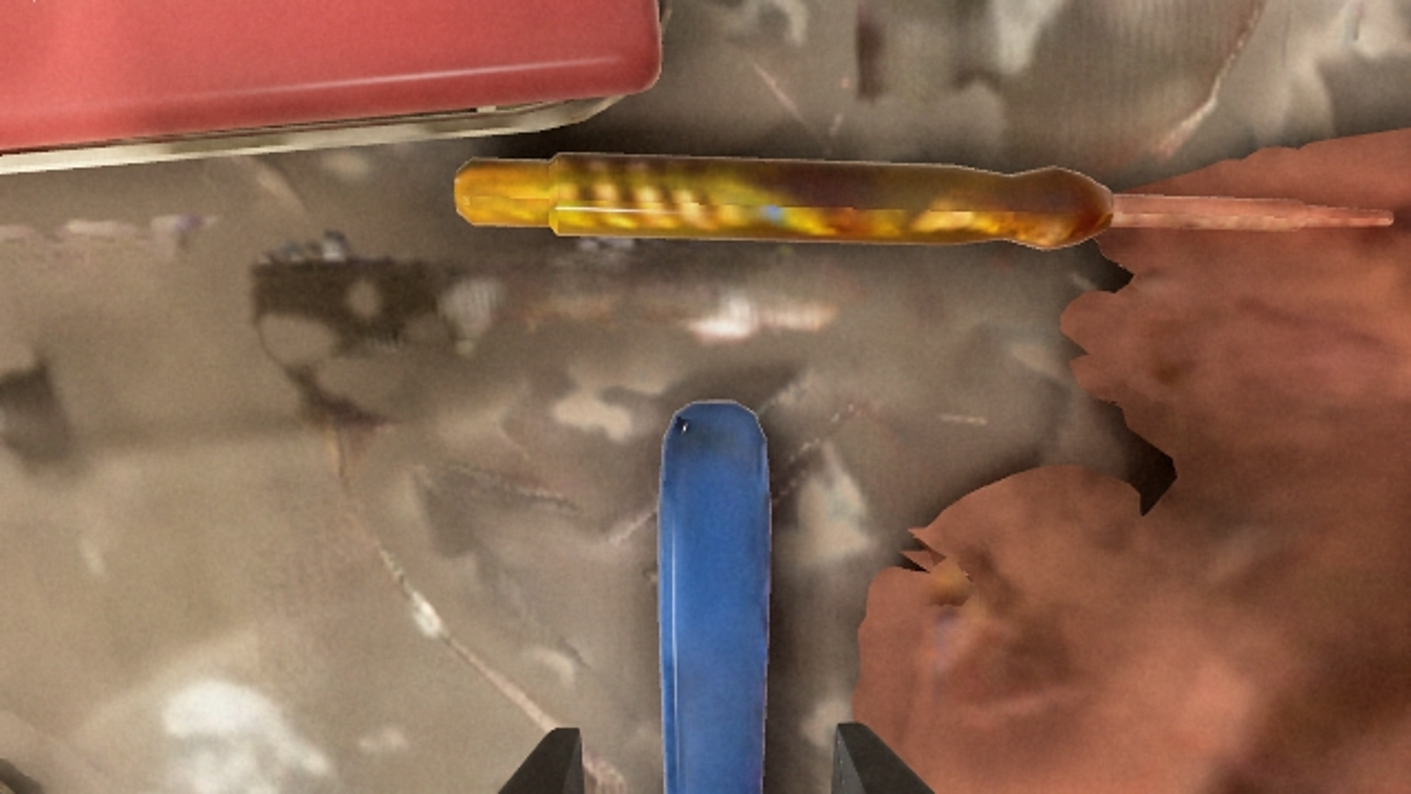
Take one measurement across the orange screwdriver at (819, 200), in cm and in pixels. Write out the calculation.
Real size ~ 12.9 cm
Edge pixels: (454, 190), (1393, 218)
Size in the image = sqrt((1393 - 454)**2 + (218 - 190)**2) = 939 px
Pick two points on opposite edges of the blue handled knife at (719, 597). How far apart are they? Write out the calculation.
Real size ~ 1.5 cm
Edge pixels: (659, 597), (769, 597)
Size in the image = 769 - 659 = 110 px
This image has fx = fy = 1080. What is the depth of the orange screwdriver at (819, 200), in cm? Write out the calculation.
Depth = focal length * real size / size in the image = 1080 * 12.9 / 939 = 14.8 cm
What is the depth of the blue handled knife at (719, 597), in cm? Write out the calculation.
Depth = focal length * real size / size in the image = 1080 * 1.5 / 110 = 14.7 cm
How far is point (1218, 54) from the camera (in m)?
0.15
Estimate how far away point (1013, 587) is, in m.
0.15
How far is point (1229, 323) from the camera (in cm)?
14.8
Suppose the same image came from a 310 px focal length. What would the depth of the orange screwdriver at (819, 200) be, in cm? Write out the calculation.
Depth = focal length * real size / size in the image = 310 * 12.9 / 939 = 4.3 cm
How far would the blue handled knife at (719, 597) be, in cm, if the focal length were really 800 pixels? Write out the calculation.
Depth = focal length * real size / size in the image = 800 * 1.5 / 110 = 10.9 cm
